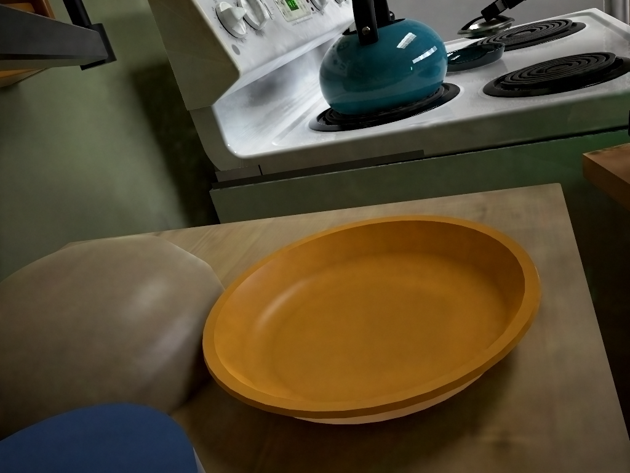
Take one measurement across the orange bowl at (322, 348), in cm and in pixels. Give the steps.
Physical size ≈ 17.0 cm
Edge pixels: (205, 362), (539, 279)
Size in the image = sqrt((539 - 205)^2 + (362 - 279)^2) = 344 px
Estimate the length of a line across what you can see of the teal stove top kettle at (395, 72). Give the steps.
Physical size ≈ 16.5 cm
Edge pixels: (334, 42), (434, 92)
Size in the image = sqrt((434 - 334)^2 + (92 - 42)^2) = 112 px
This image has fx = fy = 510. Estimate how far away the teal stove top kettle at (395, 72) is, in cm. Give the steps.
Distance from the camera = focal length * physical size / size in the image = 510 * 16.5 / 112 = 75.1 cm
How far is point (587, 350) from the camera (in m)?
0.241
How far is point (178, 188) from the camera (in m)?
0.810
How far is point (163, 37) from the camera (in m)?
0.681
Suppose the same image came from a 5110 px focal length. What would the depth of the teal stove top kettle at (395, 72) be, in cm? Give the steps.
Distance from the camera = focal length * physical size / size in the image = 5110 * 16.5 / 112 = 752.8 cm
